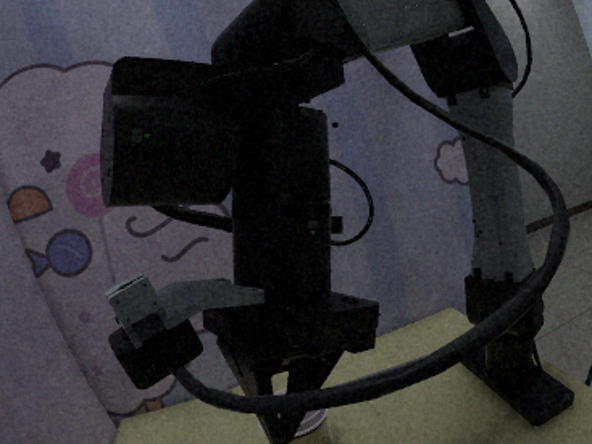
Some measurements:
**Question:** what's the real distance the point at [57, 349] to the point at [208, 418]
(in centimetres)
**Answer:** 24.7 cm.

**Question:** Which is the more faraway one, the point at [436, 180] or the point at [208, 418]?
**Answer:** The point at [436, 180].

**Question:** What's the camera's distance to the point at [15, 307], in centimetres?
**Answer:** 36.2 cm.

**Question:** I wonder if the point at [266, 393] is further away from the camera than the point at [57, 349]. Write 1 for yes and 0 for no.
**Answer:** 0

